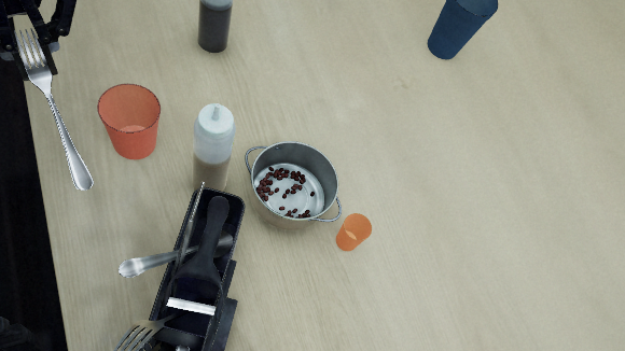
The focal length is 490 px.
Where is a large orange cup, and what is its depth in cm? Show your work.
Position in the image: (123, 122)
Edges: (118, 85), (150, 153)
Span in pixels = sqrt((150 - 118)**2 + (153 - 85)**2) = 75 px
Actual span ~ 9.7 cm
Depth = focal length * actual span / span in pixels = 490 * 9.7 / 75 = 63.4 cm
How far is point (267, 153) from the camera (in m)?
0.68
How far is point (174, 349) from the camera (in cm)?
55.8
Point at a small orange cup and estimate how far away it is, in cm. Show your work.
Position in the image: (357, 232)
Edges: (338, 246), (367, 217)
Span in pixels = sqrt((367 - 338)**2 + (246 - 217)**2) = 41 px
Actual span ~ 5.9 cm
Depth = focal length * actual span / span in pixels = 490 * 5.9 / 41 = 70.5 cm
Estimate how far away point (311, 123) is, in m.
0.78
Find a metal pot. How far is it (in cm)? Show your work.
Position in the image: (296, 154)
Edges: (287, 141), (300, 229)
Span in pixels = sqrt((300 - 287)**2 + (229 - 141)**2) = 89 px
Actual span ~ 12.5 cm
Depth = focal length * actual span / span in pixels = 490 * 12.5 / 89 = 68.8 cm
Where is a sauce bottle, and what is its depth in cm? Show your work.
Position in the image: (218, 4)
Edges: (199, 7), (231, 8)
Span in pixels = sqrt((231 - 199)**2 + (8 - 7)**2) = 32 px
Actual span ~ 4.6 cm
Depth = focal length * actual span / span in pixels = 490 * 4.6 / 32 = 70.4 cm
